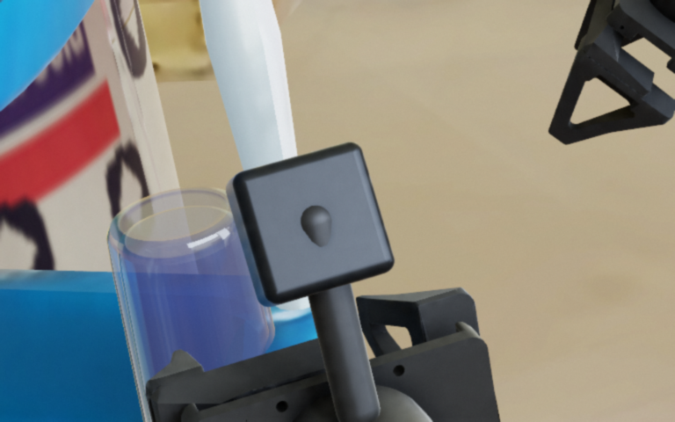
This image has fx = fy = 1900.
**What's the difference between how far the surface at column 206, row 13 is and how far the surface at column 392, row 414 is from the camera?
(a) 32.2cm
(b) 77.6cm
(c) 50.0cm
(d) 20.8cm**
(d) 20.8cm

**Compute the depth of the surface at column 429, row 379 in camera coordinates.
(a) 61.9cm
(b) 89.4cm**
(a) 61.9cm

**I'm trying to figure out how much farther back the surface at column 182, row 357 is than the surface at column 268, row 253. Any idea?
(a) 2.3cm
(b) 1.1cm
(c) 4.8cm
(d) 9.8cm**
(d) 9.8cm

